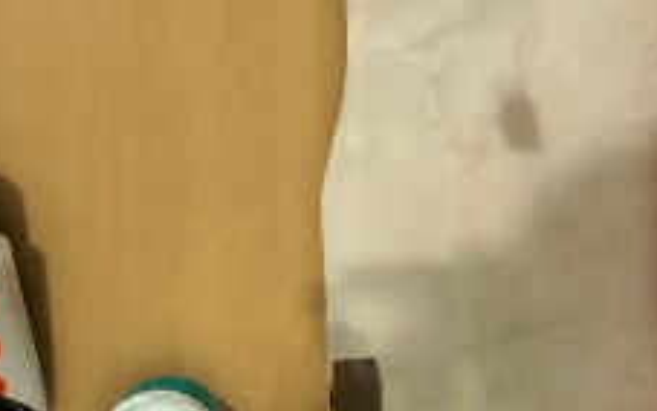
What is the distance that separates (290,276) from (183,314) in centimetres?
2.9

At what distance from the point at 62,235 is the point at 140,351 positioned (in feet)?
0.12

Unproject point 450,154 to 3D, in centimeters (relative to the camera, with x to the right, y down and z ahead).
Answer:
(3.0, -1.2, 23.6)

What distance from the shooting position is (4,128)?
0.773 ft

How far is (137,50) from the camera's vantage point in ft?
0.76

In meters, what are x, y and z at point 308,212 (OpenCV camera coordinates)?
(-0.005, 0.002, 0.242)

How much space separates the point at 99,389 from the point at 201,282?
0.04m

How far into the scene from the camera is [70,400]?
0.25 m

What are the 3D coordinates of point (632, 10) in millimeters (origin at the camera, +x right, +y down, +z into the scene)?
(71, -46, 230)

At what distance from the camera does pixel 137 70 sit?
23.3 cm

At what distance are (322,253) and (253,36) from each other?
0.183 feet

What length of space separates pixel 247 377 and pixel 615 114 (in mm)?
114

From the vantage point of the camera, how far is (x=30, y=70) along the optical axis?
233mm

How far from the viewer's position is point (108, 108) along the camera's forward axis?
0.771 ft

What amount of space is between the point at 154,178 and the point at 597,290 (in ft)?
0.38

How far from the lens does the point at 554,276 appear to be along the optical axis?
0.807 ft

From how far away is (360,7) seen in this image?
0.23 m

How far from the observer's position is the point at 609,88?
23.4 cm
